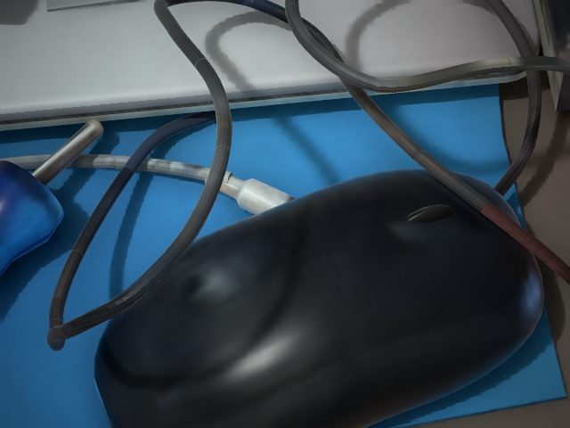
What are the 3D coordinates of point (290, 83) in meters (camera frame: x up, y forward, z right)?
(0.038, 0.528, 0.002)

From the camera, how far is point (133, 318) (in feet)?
1.596

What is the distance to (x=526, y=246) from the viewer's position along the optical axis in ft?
1.625

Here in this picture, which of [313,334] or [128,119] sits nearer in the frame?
[313,334]

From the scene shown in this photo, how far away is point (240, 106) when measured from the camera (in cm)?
53.5

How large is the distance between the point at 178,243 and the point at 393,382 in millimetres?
85

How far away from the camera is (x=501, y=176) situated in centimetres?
53.4

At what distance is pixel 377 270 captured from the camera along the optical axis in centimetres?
47.5

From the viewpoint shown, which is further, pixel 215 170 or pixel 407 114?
pixel 407 114

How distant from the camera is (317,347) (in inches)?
18.36

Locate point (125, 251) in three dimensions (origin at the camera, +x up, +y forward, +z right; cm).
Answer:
(-1.1, 52.5, -4.6)

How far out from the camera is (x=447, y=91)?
54.8 centimetres

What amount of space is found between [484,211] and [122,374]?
107 millimetres

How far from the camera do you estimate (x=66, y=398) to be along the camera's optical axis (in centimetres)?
50.4

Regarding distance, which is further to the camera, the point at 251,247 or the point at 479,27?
the point at 479,27

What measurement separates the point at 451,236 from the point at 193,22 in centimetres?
10.7

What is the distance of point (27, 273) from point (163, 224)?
42mm

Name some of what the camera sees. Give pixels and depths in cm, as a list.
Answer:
- blue handled screwdriver [28, 196]: 50.6 cm
- mouse cord [223, 117]: 45.2 cm
